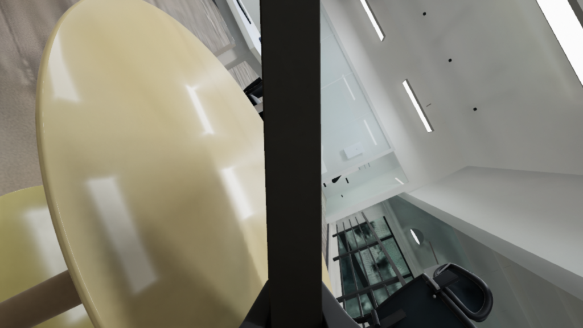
depth excess of pixel [266, 237] over pixel [172, 232]: 152 millimeters
more remote of pixel [41, 201] and pixel [56, 216]: Pixel [41, 201]
pixel [62, 188] camera range: 116 millimeters
viewer distance to pixel [80, 248]: 112 millimeters
pixel [76, 237] observed depth: 113 millimeters
